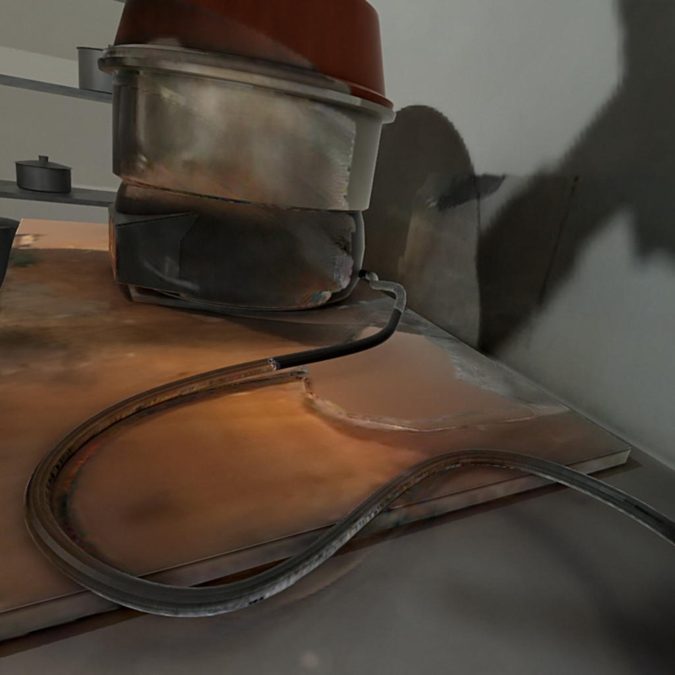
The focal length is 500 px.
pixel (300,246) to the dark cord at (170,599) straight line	342 mm
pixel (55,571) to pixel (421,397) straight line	242 mm
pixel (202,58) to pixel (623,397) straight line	410 mm
